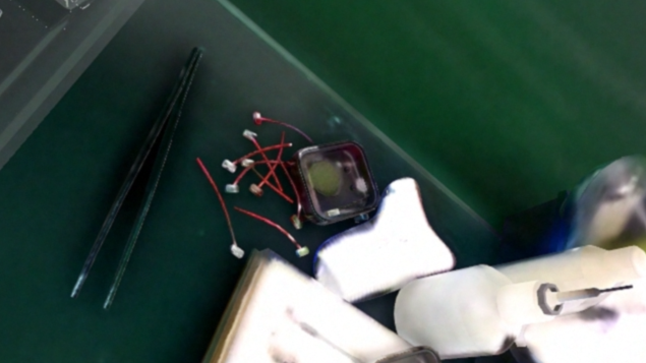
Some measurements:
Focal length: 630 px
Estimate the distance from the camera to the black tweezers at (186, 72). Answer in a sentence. The camera is separated from the black tweezers at (186, 72) by 26.4 cm.
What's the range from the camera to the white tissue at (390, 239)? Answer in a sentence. The z-distance from the camera to the white tissue at (390, 239) is 31.0 cm.
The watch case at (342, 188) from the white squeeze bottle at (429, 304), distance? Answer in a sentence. The segment joining the watch case at (342, 188) and the white squeeze bottle at (429, 304) has a length of 6.9 cm.
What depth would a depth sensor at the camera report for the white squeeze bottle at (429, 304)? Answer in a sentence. The range from the camera to the white squeeze bottle at (429, 304) is 28.6 cm.
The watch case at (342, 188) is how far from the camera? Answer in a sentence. The camera sees the watch case at (342, 188) at a depth of 30.8 cm.
